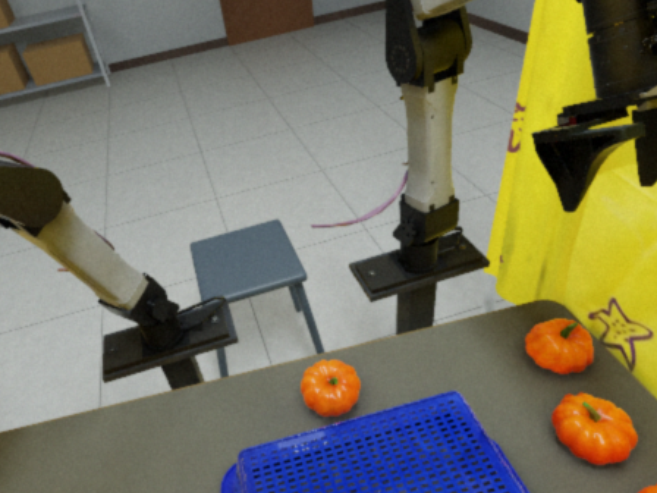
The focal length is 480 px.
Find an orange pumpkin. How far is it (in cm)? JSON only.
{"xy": [584, 415], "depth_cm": 57.2}
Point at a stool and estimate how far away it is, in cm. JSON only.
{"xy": [244, 257], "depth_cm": 142.2}
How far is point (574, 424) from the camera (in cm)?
56.6
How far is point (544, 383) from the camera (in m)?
0.660
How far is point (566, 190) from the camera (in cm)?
46.9
